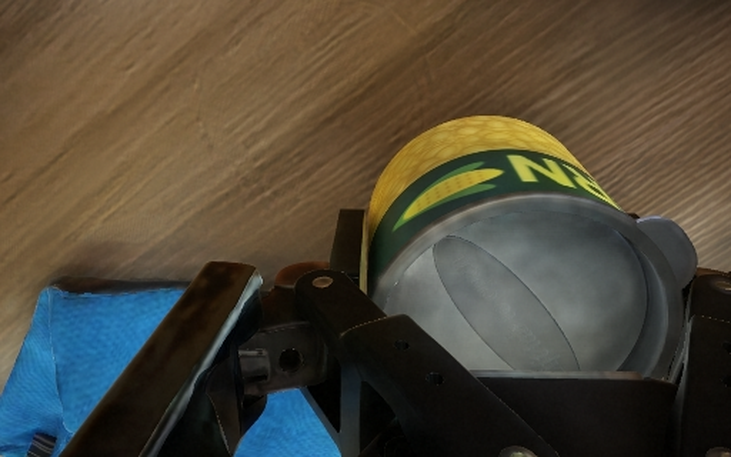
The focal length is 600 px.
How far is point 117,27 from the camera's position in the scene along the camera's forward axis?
7.49 inches

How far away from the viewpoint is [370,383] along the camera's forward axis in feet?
0.30

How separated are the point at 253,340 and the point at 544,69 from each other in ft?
0.45

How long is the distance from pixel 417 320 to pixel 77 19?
14.6 centimetres

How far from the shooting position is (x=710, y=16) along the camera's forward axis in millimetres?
191

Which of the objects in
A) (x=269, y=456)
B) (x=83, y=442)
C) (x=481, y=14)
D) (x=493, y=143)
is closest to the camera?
(x=83, y=442)

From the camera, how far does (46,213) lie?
0.22m

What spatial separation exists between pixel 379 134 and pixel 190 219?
0.08m

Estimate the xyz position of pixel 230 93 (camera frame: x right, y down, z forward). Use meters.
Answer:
(-0.045, -0.045, 0.200)

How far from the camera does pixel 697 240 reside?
22.8 centimetres

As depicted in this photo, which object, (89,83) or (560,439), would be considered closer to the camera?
(560,439)

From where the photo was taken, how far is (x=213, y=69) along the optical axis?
196 mm

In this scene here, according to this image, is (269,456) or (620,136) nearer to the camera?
(620,136)

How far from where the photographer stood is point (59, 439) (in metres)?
0.26

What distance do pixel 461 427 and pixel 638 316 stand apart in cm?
7.0

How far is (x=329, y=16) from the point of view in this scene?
0.19m

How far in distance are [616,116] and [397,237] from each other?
121 mm

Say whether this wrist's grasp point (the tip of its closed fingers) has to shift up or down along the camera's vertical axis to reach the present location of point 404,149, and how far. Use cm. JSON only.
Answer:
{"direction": "up", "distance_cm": 2.1}

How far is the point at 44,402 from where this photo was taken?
25.1 cm

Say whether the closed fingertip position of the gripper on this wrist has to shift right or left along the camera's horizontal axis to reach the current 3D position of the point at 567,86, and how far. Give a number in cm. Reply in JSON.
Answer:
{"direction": "right", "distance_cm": 3.5}

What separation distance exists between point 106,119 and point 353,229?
0.358 feet

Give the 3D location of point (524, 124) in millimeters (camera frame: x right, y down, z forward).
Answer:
(42, -27, 157)

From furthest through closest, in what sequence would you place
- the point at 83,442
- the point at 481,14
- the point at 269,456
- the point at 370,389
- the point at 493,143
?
1. the point at 269,456
2. the point at 481,14
3. the point at 493,143
4. the point at 370,389
5. the point at 83,442

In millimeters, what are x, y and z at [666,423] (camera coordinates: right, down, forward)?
(44, 28, 87)

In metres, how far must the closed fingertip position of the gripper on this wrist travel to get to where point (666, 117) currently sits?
0.09

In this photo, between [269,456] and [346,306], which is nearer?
[346,306]

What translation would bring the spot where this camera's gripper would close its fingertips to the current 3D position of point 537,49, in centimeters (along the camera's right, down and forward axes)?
(2.3, -5.8, 2.5)
